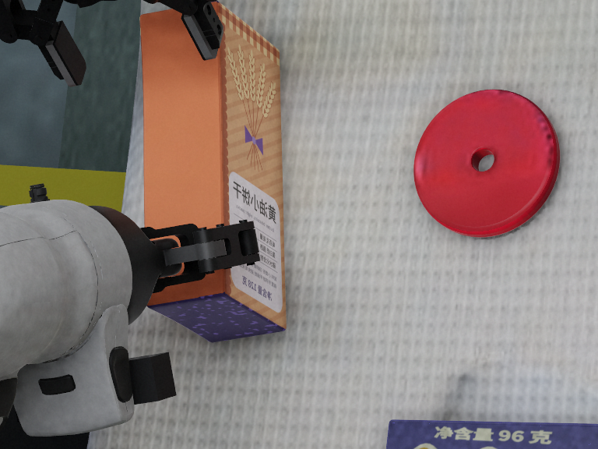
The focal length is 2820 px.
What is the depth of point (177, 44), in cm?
178.5
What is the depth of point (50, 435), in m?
1.585
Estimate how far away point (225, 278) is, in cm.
172.3
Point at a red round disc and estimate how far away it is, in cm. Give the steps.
Position in the image: (470, 206)
Edges: (432, 217), (541, 109)
Apparent size = √((541 - 432)² + (217 - 109)²) = 153 px
Physical size ≈ 9.5 cm
Distance from the camera = focal length · physical size / apparent size = 2820 · 9.5 / 153 = 175.1 cm
